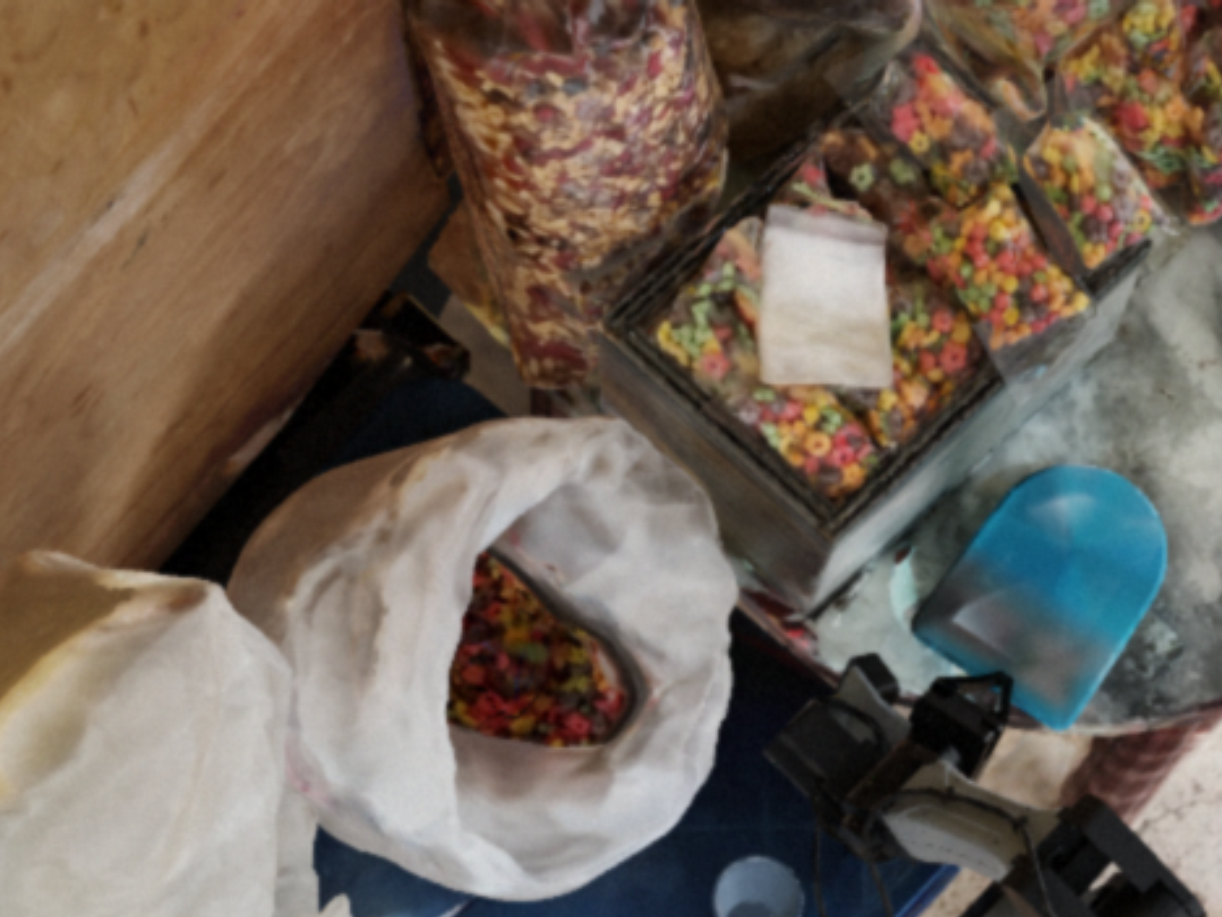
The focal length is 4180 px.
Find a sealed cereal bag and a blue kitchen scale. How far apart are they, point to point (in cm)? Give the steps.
Sealed cereal bag: pixel (1069, 176), depth ≈ 318.1 cm
Blue kitchen scale: pixel (1006, 591), depth ≈ 331.1 cm
Gap across the image ≈ 31.1 cm
Depth gap = 331.1 - 318.1 = 13.0 cm
Straight-line distance = √(gap across the image² + depth gap²) = √(31.1² + 13.0²) = 33.7 cm
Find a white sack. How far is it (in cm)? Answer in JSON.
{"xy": [22, 777], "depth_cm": 288.0}
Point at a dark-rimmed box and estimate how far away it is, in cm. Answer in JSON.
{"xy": [821, 552], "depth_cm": 317.8}
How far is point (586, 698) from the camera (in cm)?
339.1
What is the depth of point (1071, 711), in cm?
328.8
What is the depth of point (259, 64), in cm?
298.9
